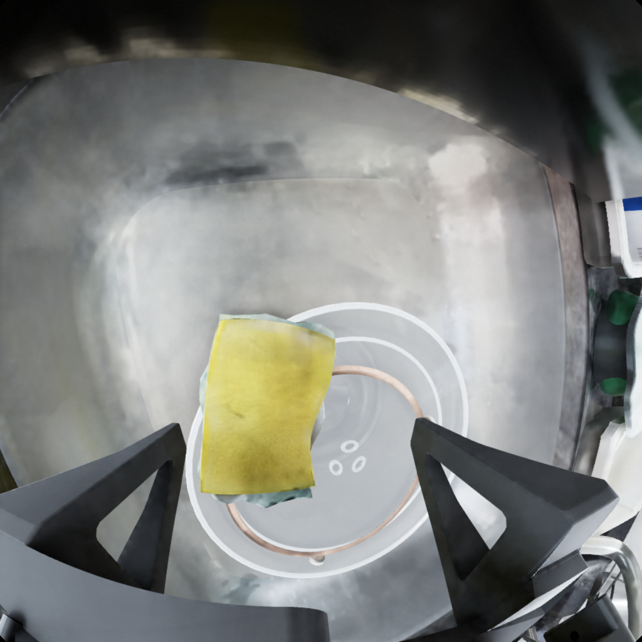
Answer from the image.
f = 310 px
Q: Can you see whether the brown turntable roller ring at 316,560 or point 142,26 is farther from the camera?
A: The brown turntable roller ring at 316,560 is farther.
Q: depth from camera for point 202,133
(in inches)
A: Estimated at 5.9 inches.
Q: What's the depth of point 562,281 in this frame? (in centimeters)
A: Point 562,281 sits about 17.8 centimeters away.
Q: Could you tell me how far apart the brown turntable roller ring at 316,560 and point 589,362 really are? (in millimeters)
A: It's about 268 millimeters.
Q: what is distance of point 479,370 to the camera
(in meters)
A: Approximately 0.256 meters.
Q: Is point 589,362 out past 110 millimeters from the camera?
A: yes
